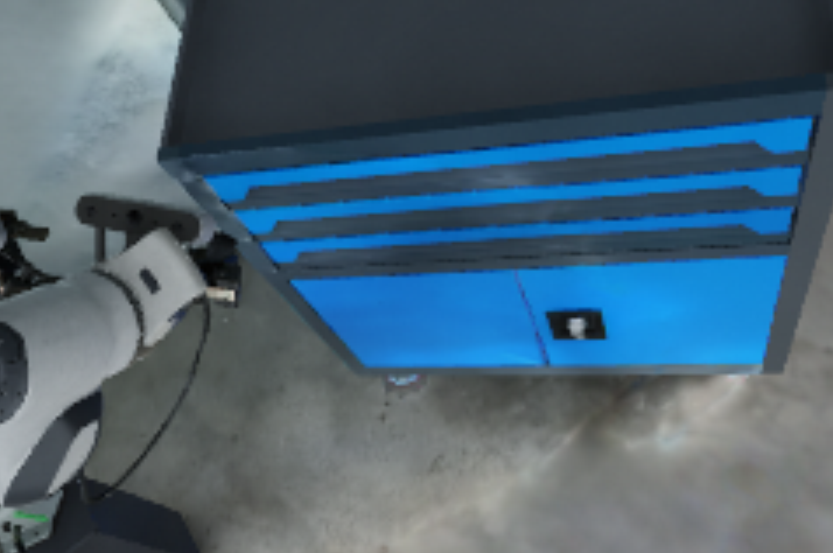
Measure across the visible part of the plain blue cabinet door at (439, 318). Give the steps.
Physical size ~ 35.2 cm
Edge pixels: (329, 323), (531, 315)
Size in pixels = sqrt((531 - 329)**2 + (323 - 315)**2) = 202 px
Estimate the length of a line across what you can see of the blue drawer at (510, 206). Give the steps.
Physical size ~ 69.6 cm
Edge pixels: (248, 227), (797, 185)
Size in pixels = sqrt((797 - 248)**2 + (227 - 185)**2) = 551 px
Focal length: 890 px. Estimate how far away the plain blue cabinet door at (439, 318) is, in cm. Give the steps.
Depth = focal length * physical size / size in pixels = 890 * 35.2 / 202 = 155.1 cm
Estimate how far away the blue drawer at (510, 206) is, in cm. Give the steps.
Depth = focal length * physical size / size in pixels = 890 * 69.6 / 551 = 112.4 cm
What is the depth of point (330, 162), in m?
1.115
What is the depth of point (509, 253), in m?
1.278
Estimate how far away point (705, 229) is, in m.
1.167
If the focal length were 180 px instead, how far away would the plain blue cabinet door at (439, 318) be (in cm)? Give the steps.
Depth = focal length * physical size / size in pixels = 180 * 35.2 / 202 = 31.4 cm
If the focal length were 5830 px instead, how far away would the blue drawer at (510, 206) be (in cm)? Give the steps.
Depth = focal length * physical size / size in pixels = 5830 * 69.6 / 551 = 736.4 cm
